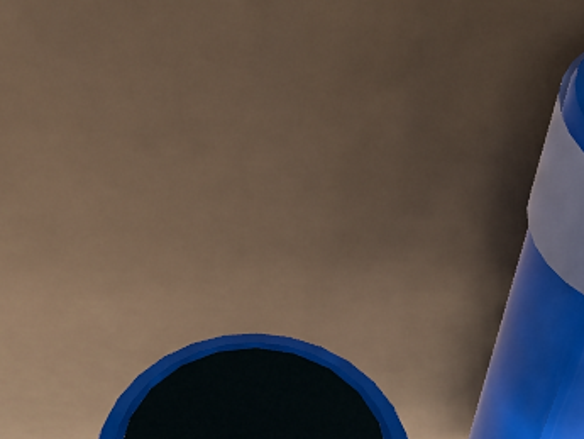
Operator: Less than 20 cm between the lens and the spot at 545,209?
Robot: Yes
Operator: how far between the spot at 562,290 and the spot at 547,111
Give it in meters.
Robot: 0.019 m
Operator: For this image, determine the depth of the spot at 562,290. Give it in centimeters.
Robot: 11.2 cm
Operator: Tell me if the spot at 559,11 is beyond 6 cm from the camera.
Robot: Yes
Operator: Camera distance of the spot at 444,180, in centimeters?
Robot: 12.6 cm
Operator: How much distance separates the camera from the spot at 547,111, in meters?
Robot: 0.118 m
